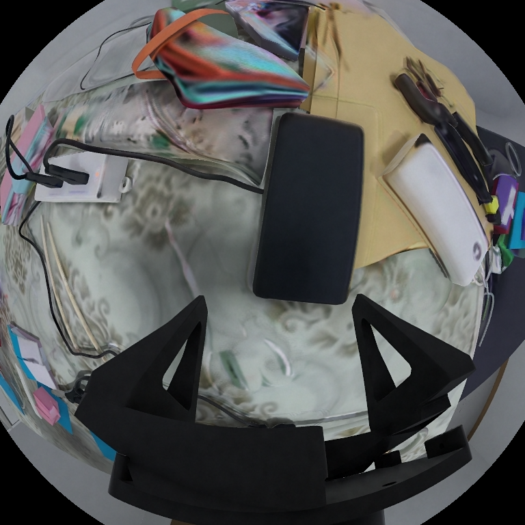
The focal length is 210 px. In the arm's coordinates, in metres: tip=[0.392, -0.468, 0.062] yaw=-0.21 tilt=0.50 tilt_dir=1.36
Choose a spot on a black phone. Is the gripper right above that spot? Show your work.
Black phone: at (321, 236)
Spot straight below the gripper: (276, 284)
Error right in the image: about 0.036 m
Error up in the image: about 0.039 m
Image right, in the arm's axes = (cos(yaw), sin(yaw)) = (cos(-0.21), sin(-0.21)) = (0.978, -0.208)
Image up, in the arm's axes = (-sin(yaw), cos(yaw)) = (0.208, 0.978)
Move = error right * image right + error up * image up = 0.036 * (0.978, -0.208) + 0.039 * (0.208, 0.978) = (0.043, 0.031) m
Goal = tip + move = (0.392, -0.468) + (0.043, 0.031) = (0.435, -0.437) m
Distance to move = sqrt(0.043^2 + 0.031^2) = 0.053 m
Lined up (within 0.02 m)? 0.053 >= 0.02, so no
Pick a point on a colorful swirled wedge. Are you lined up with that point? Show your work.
Colorful swirled wedge: at (202, 61)
Spot straight below the gripper: (276, 284)
Error right in the image: about -0.051 m
Error up in the image: about 0.160 m
Image right, in the arm's axes = (cos(yaw), sin(yaw)) = (cos(-0.21), sin(-0.21)) = (0.978, -0.208)
Image up, in the arm's axes = (-sin(yaw), cos(yaw)) = (0.208, 0.978)
Move = error right * image right + error up * image up = -0.051 * (0.978, -0.208) + 0.160 * (0.208, 0.978) = (-0.017, 0.167) m
Goal = tip + move = (0.392, -0.468) + (-0.017, 0.167) = (0.375, -0.301) m
Distance to move = sqrt((-0.017)^2 + 0.167^2) = 0.168 m
Lined up (within 0.02 m)? 0.168 >= 0.02, so no
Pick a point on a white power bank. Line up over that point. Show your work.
White power bank: at (450, 205)
Spot straight below the gripper: (276, 284)
Error right in the image: about 0.163 m
Error up in the image: about 0.075 m
Image right, in the arm's axes = (cos(yaw), sin(yaw)) = (cos(-0.21), sin(-0.21)) = (0.978, -0.208)
Image up, in the arm's axes = (-sin(yaw), cos(yaw)) = (0.208, 0.978)
Move = error right * image right + error up * image up = 0.163 * (0.978, -0.208) + 0.075 * (0.208, 0.978) = (0.175, 0.039) m
Goal = tip + move = (0.392, -0.468) + (0.175, 0.039) = (0.567, -0.429) m
Distance to move = sqrt(0.175^2 + 0.039^2) = 0.179 m
Already lined up (within 0.02 m)? 0.179 >= 0.02, so no
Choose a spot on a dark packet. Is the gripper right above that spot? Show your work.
Dark packet: at (286, 39)
Spot straight below the gripper: (276, 284)
Error right in the image: about 0.013 m
Error up in the image: about 0.251 m
Image right, in the arm's axes = (cos(yaw), sin(yaw)) = (cos(-0.21), sin(-0.21)) = (0.978, -0.208)
Image up, in the arm's axes = (-sin(yaw), cos(yaw)) = (0.208, 0.978)
Move = error right * image right + error up * image up = 0.013 * (0.978, -0.208) + 0.251 * (0.208, 0.978) = (0.065, 0.243) m
Goal = tip + move = (0.392, -0.468) + (0.065, 0.243) = (0.457, -0.225) m
Distance to move = sqrt(0.065^2 + 0.243^2) = 0.252 m
Lined up (within 0.02 m)? 0.252 >= 0.02, so no
